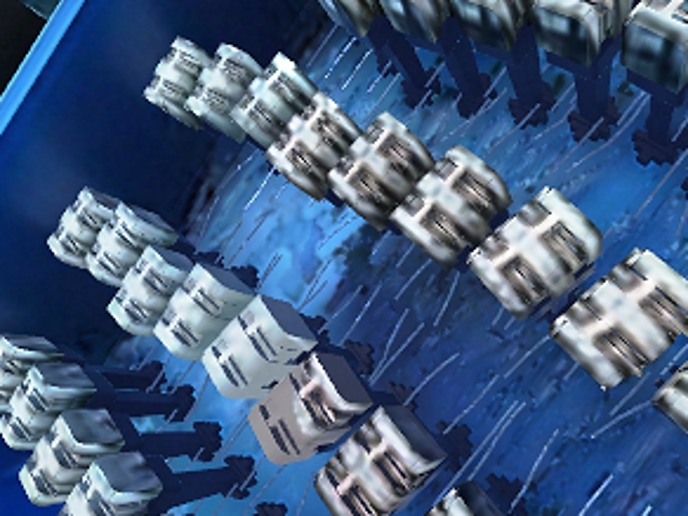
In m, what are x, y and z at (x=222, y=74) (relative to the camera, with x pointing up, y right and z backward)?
(0.041, -0.026, -0.113)

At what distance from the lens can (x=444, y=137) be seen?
0.129m

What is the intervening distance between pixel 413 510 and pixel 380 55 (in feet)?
0.430

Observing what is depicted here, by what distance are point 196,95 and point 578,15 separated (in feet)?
0.279

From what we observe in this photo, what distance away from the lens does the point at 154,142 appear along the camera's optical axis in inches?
5.82

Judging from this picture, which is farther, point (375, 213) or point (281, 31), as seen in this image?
point (281, 31)

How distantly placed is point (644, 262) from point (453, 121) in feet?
0.282

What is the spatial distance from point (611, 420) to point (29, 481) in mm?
129

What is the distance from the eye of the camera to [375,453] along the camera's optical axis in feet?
0.230

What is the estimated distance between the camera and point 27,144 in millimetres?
127

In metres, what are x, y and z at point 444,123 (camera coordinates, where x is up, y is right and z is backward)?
(0.037, 0.030, -0.130)

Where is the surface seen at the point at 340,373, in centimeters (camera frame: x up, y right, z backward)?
(-2.1, 0.0, -8.3)

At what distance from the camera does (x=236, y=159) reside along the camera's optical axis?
0.170 metres

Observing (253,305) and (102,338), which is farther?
(102,338)

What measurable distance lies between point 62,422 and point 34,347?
30 millimetres

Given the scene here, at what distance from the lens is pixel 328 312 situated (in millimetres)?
137

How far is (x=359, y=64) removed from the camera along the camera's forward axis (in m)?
0.152

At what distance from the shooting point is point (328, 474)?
74mm

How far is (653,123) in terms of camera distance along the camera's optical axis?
0.311 ft

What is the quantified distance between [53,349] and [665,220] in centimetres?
15.7
